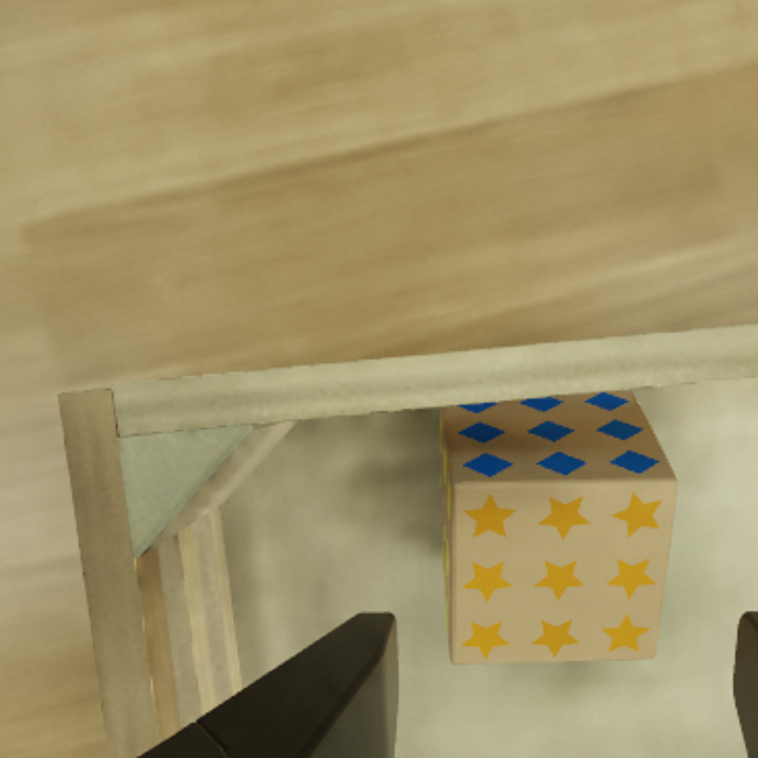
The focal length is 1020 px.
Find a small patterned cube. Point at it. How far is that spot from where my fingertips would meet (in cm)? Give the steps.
Where the fingertips would meet: at (565, 658), depth ≈ 11.3 cm
Small patterned cube: at (540, 591), depth ≈ 14.0 cm
Forward = object depth − fingertip depth = 14.0 − 11.3 = 2.7 cm
Right of the fingertips ≈ 0.0 cm
Down from the fingertips ≈ -0.5 cm
Straight-line distance = √(forward² + right² + down²) = √(2.7² + 0.0² + (-0.5)²) = 2.7 cm
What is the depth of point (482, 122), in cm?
16.6
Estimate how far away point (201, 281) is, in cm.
16.8
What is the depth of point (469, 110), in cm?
16.6
